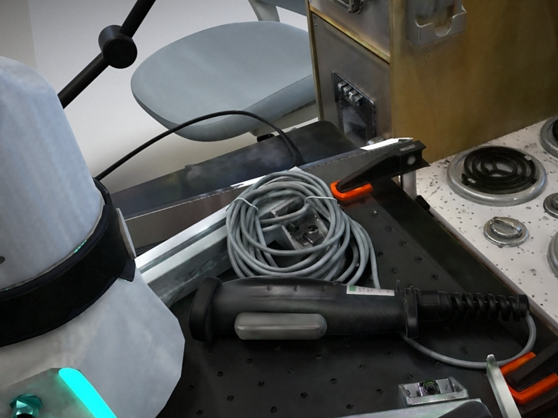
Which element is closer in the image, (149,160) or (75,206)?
(75,206)

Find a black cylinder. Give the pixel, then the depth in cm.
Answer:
(382, 310), 45.7 cm

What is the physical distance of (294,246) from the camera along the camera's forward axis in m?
0.560

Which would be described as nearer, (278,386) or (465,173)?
(278,386)

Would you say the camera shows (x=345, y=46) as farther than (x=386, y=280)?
Yes

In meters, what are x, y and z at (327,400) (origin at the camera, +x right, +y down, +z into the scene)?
(0.036, 0.142, 0.443)

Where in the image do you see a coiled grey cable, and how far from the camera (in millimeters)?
(247, 227), 545 millimeters

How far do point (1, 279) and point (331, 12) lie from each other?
2.347ft

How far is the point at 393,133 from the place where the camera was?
0.847 m

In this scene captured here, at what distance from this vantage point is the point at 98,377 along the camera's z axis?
35.6 centimetres

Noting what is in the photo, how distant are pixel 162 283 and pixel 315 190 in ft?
0.548

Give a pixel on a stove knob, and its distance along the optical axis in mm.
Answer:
[498,224], 759 mm

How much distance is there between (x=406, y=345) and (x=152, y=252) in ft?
0.780

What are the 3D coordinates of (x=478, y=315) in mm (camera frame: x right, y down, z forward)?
(161, 86, 483)

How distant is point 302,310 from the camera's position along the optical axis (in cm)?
46.5

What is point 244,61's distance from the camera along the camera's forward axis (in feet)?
4.752

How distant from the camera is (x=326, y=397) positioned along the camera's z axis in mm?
445

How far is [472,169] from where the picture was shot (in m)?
0.853

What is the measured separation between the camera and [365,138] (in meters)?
1.021

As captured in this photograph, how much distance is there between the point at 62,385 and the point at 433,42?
24.78 inches
